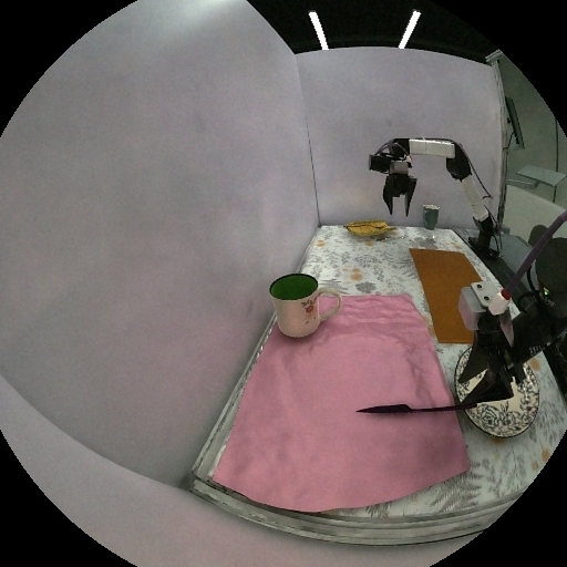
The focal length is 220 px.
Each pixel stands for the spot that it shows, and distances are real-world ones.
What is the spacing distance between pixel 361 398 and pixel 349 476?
0.461ft

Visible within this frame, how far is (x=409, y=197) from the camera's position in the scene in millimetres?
570

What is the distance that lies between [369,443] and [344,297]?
369mm

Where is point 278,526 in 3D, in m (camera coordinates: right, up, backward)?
(-0.008, -0.368, -0.184)

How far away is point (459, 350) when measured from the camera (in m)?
0.35

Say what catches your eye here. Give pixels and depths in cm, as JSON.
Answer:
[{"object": "pink cloth placemat", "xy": [357, 354], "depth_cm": 40.7}, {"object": "dark purple knife", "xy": [389, 408], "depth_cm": 29.0}, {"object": "yellow woven basket", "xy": [373, 232], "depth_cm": 84.5}, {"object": "cream mug", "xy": [303, 288], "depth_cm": 50.8}]

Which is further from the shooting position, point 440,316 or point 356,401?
point 440,316

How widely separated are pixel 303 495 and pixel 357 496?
0.07 metres

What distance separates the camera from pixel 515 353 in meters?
0.12

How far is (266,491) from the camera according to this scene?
21.1cm

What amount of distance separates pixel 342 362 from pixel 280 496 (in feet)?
0.89

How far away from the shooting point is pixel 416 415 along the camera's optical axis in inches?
10.49

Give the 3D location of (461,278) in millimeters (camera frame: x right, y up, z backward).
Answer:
(563, 16, -537)

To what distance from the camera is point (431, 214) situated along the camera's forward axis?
0.84 meters

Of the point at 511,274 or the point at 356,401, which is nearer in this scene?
the point at 356,401

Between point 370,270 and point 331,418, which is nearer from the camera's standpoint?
point 331,418

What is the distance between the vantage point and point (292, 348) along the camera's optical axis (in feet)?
1.47

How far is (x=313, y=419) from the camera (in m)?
0.31
